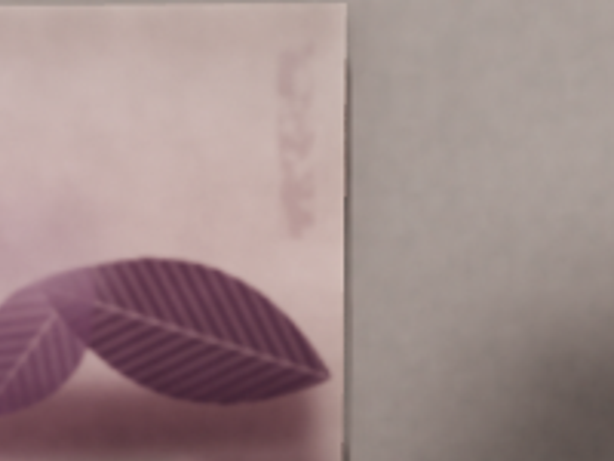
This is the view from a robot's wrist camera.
Q1. From the camera, how far is point column 517, row 364? (in mm) Don't use digits.
A1. one hundred twenty-six millimetres

Q2. What depth would a depth sensor at the camera report for point column 26, row 318? (in mm) Don't use digits.
A2. one hundred fifteen millimetres

Q3. distance camera point column 569, row 358
(in mm) Don't use digits.
A3. one hundred twenty-seven millimetres

Q4. Camera-to-point column 198, row 284 range? (in mm) Don't use digits.
A4. one hundred seventeen millimetres

Q5. does the camera sit more than 70 millimetres from point column 391, row 63
Reply YES or NO.
A5. YES

Q6. Please estimate how far point column 198, row 284 lies from point column 569, row 358. (in mm) Don't use digits.
A6. fifty-seven millimetres

Q7. Please verify whether the lens is less than 200 millimetres from point column 382, row 271. Reply YES or NO.
A7. YES

Q8. Is point column 75, row 59 nearer than 300 millimetres to the camera or not? Reply YES or NO.
A8. YES

